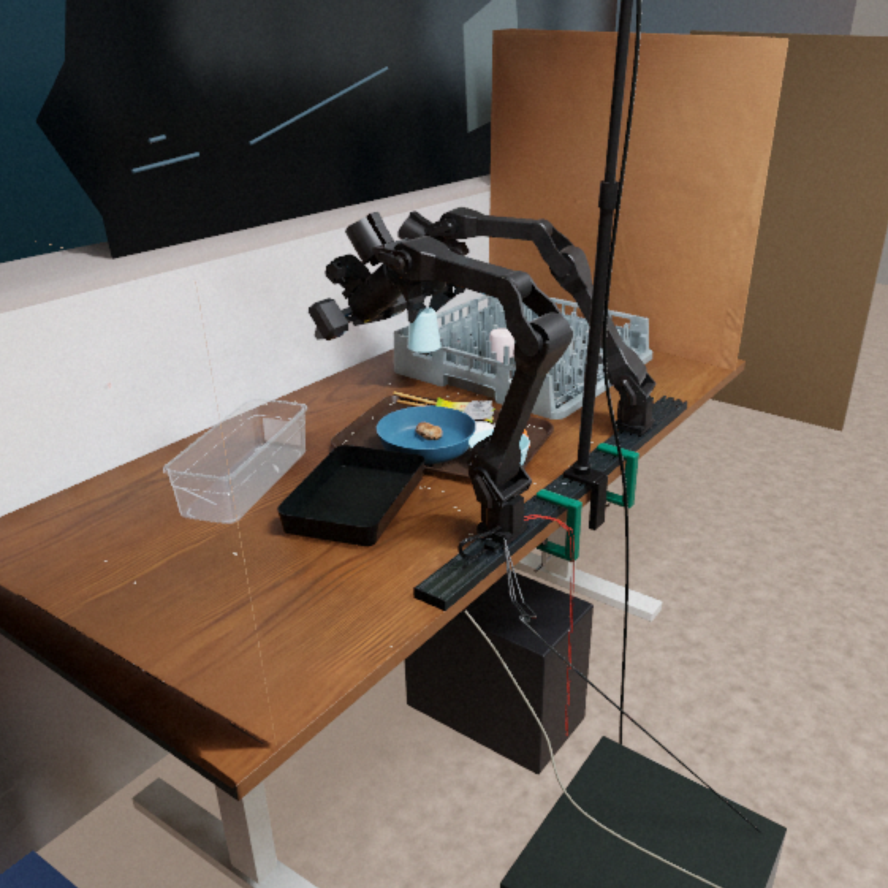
Question: longest dimension the clear plastic bin at [269, 453]
Measure in m.
Answer: 0.32

Question: Estimate depth: the light blue cup at [423, 325]. Measure in m.
Answer: 1.87

